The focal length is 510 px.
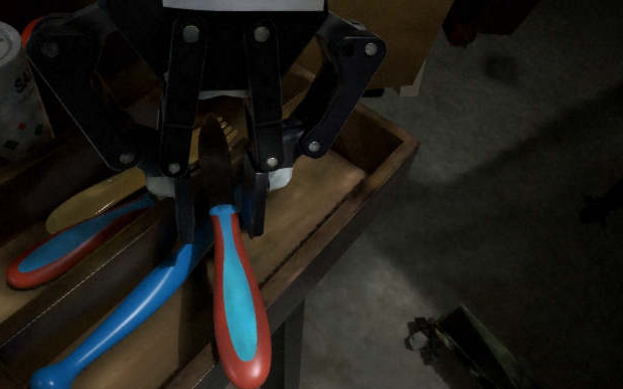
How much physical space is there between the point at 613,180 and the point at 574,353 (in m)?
0.60

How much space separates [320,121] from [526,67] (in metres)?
1.72

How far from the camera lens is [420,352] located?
101.6 centimetres

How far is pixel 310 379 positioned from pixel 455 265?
434 millimetres

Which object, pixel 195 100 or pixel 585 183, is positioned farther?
pixel 585 183

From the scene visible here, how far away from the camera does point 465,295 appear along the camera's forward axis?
3.671ft

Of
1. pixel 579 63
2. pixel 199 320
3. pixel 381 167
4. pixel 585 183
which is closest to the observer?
pixel 199 320

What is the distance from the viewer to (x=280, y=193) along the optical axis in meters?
0.32

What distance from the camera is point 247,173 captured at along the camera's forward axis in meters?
0.24

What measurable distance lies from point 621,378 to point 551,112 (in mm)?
839

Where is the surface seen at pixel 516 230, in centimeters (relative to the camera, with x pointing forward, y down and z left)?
(126.3, 8.9, -50.6)

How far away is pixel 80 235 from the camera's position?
0.880ft

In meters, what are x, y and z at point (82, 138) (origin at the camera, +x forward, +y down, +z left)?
(0.272, -0.030, 0.122)

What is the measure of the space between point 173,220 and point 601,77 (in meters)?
1.90

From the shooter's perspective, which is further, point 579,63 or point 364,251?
point 579,63

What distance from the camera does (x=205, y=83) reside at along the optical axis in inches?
7.80

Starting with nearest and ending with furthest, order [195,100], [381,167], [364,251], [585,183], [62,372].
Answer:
[195,100] < [62,372] < [381,167] < [364,251] < [585,183]

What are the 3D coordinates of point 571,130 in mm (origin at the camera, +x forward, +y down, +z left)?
(1556, -196, -788)

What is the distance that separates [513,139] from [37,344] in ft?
4.79

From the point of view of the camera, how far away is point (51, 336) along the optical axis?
0.23 m

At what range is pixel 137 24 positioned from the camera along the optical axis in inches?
7.04

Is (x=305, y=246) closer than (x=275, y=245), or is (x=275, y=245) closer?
(x=305, y=246)

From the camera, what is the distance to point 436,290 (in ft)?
3.65
